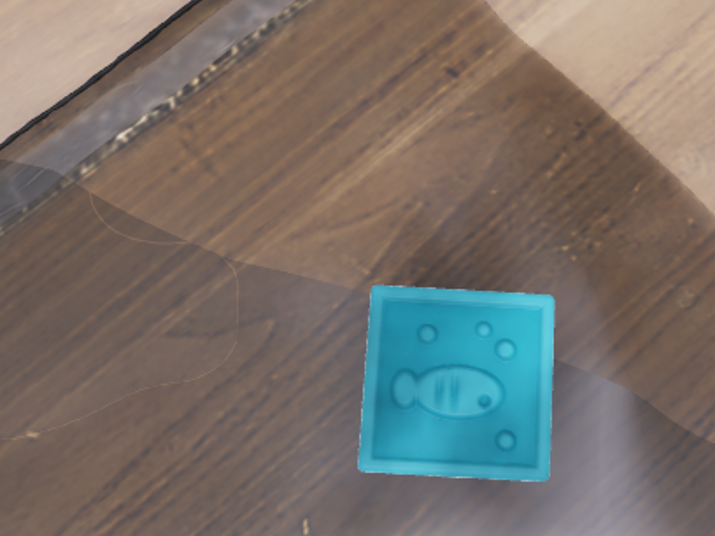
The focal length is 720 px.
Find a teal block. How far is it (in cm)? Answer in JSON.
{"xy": [456, 372], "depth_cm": 20.4}
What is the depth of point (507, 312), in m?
0.21
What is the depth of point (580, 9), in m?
0.29
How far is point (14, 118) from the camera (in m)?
0.28
